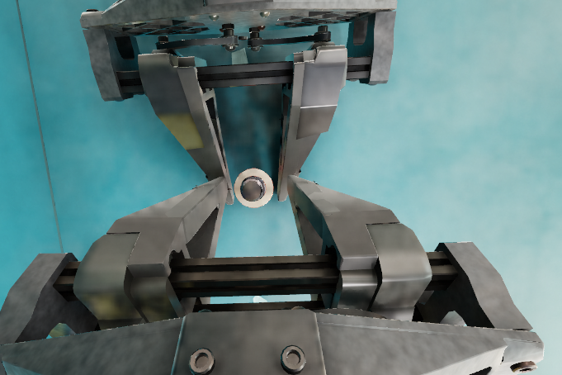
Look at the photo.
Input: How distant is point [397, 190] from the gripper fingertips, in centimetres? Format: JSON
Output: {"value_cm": 11.6}
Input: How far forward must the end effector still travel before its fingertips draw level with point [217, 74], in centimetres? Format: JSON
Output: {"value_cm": 1.9}
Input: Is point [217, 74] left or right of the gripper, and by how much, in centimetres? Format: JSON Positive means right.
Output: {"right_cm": -2.0}
